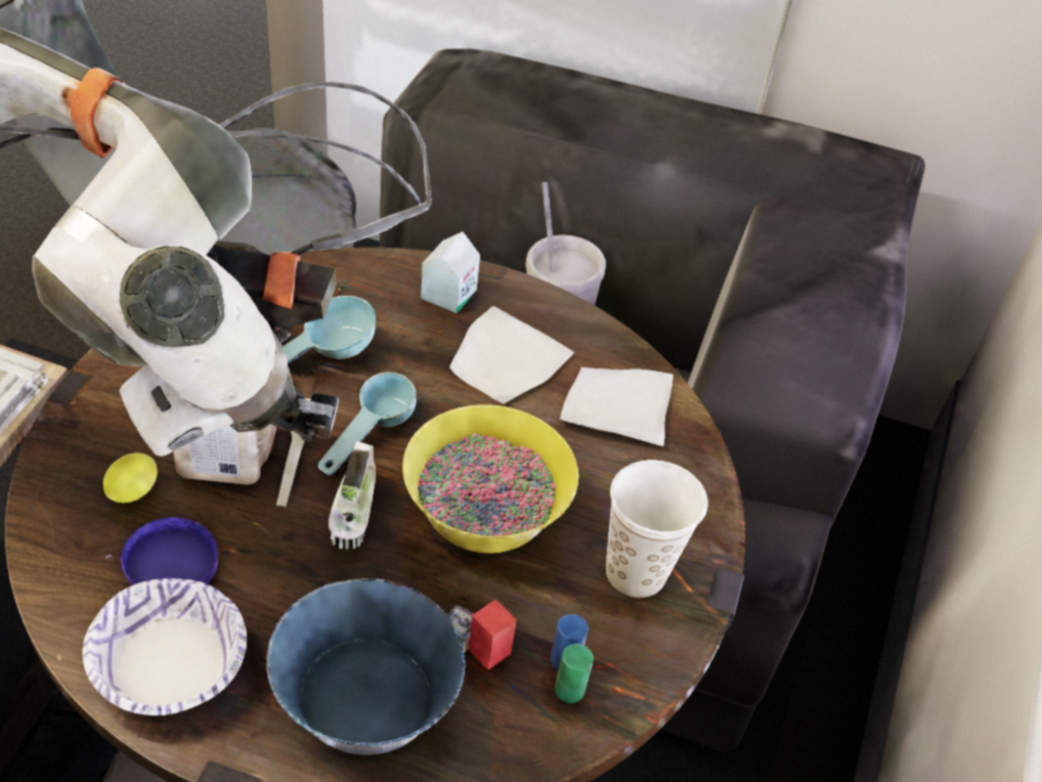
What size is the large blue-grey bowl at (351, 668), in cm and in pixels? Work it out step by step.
True size ≈ 16.5 cm
Opposite edges: (300, 597), (429, 726)
Apparent size = √((429 - 300)² + (726 - 597)²) = 182 px
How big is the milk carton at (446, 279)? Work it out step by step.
True size ≈ 8.4 cm
Opposite edges: (428, 301), (473, 247)
Apparent size = √((473 - 428)² + (301 - 247)²) = 70 px
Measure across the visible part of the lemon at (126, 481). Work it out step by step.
True size ≈ 5.9 cm
Opposite edges: (110, 498), (150, 457)
Apparent size = √((150 - 110)² + (498 - 457)²) = 57 px
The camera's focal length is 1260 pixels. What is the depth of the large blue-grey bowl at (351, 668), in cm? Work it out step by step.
Distance = focal length · true size / apparent size = 1260 · 16.5 / 182 = 114.2 cm
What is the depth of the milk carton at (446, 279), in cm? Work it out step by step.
Distance = focal length · true size / apparent size = 1260 · 8.4 / 70 = 151.2 cm
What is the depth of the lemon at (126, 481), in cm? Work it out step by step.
Distance = focal length · true size / apparent size = 1260 · 5.9 / 57 = 130.4 cm
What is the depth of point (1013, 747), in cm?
140.0
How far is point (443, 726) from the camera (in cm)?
114.6
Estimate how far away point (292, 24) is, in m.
2.771
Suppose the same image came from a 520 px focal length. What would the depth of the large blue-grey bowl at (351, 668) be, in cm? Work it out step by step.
Distance = focal length · true size / apparent size = 520 · 16.5 / 182 = 47.1 cm
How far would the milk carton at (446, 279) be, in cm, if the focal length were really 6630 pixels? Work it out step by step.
Distance = focal length · true size / apparent size = 6630 · 8.4 / 70 = 795.6 cm
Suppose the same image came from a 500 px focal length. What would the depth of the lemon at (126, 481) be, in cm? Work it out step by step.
Distance = focal length · true size / apparent size = 500 · 5.9 / 57 = 51.8 cm
